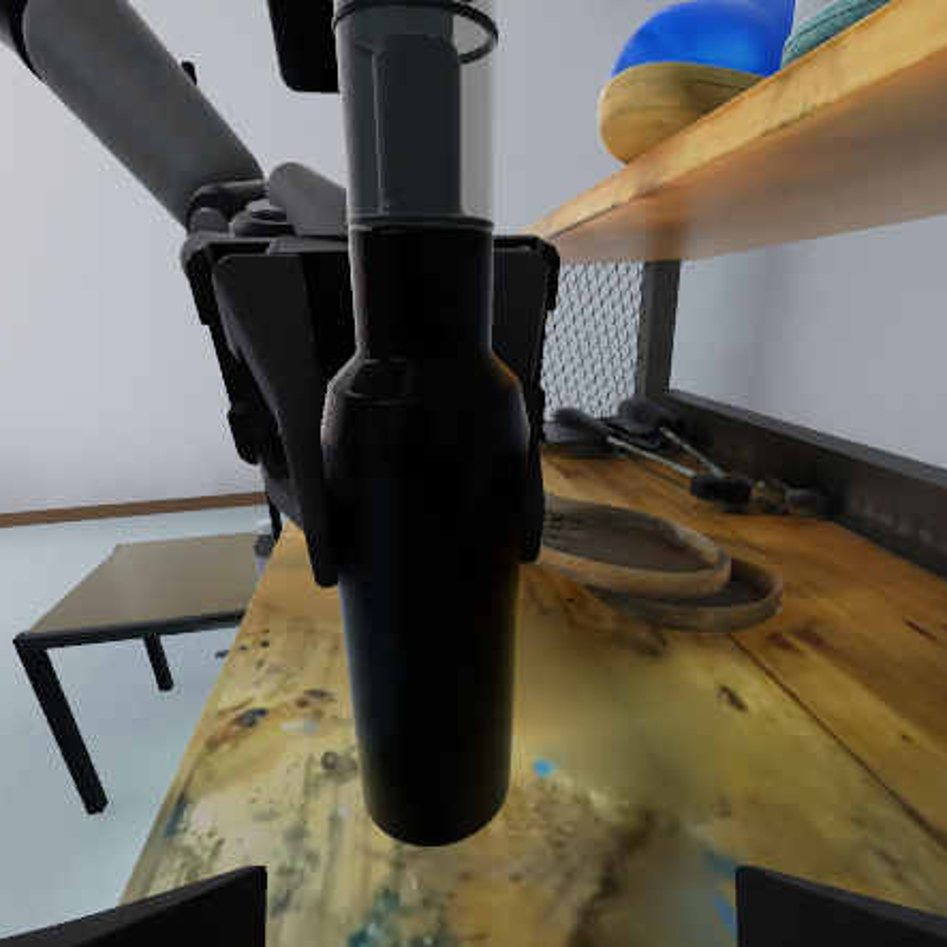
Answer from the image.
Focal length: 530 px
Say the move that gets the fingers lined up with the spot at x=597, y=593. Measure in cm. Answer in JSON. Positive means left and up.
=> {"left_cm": -7.8, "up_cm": 2.7}
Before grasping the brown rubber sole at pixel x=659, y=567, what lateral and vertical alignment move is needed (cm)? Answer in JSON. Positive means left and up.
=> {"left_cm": -11.6, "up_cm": 4.4}
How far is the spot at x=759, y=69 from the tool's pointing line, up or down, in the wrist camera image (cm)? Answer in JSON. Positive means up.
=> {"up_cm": 27.0}
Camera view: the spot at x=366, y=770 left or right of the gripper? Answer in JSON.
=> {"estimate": "left"}
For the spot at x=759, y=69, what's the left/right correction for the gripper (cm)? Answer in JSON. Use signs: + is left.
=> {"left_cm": -12.4}
